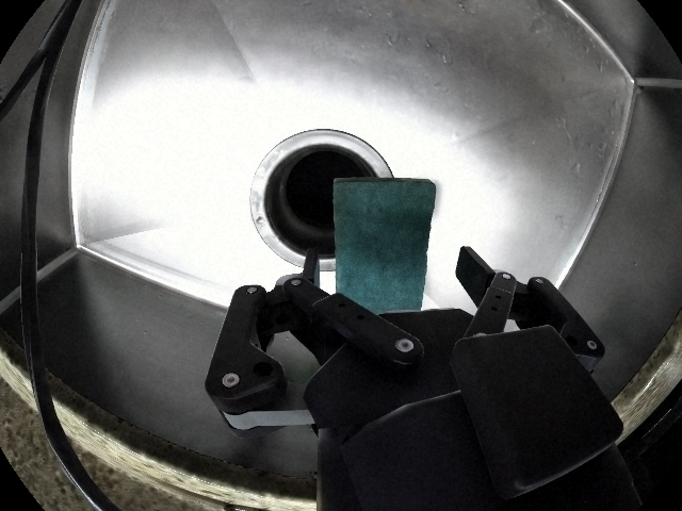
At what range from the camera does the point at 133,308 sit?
182 mm

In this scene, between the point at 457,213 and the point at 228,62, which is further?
the point at 457,213

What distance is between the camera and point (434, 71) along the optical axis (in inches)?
6.00

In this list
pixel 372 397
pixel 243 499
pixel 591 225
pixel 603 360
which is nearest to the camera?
pixel 372 397

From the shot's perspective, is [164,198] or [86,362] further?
[164,198]

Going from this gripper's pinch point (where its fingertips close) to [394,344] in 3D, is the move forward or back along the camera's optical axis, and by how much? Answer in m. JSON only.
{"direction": "back", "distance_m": 0.097}

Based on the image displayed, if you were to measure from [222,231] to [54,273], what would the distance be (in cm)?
19.7

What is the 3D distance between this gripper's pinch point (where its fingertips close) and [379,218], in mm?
27

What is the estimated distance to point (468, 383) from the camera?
1.37 inches

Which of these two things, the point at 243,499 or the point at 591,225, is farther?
the point at 591,225

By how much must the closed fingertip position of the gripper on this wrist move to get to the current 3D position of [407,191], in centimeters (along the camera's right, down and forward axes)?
(1.6, -4.1, 0.5)

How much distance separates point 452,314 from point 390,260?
0.105 metres

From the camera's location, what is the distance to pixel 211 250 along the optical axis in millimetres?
211

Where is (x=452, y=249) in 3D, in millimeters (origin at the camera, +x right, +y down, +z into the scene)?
(94, -5, 214)

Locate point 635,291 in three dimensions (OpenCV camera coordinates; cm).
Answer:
(25.2, 3.1, 12.9)

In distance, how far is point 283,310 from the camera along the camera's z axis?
110 mm

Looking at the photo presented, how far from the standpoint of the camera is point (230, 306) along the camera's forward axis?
9.7 cm

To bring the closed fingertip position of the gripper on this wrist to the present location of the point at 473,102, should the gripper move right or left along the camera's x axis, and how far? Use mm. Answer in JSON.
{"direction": "right", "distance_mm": 69}

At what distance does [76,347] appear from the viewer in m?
0.123

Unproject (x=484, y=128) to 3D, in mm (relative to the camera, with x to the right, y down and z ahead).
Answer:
(109, -97, 169)

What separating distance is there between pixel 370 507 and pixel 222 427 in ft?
0.490

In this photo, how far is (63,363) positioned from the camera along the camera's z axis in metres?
0.107

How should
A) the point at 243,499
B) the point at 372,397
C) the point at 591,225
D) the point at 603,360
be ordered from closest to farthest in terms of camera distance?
the point at 372,397 < the point at 243,499 < the point at 603,360 < the point at 591,225

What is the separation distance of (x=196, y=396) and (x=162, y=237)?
13.9cm

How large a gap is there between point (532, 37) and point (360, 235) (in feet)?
0.736

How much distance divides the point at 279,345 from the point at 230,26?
0.257 metres

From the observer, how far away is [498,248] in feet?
0.694
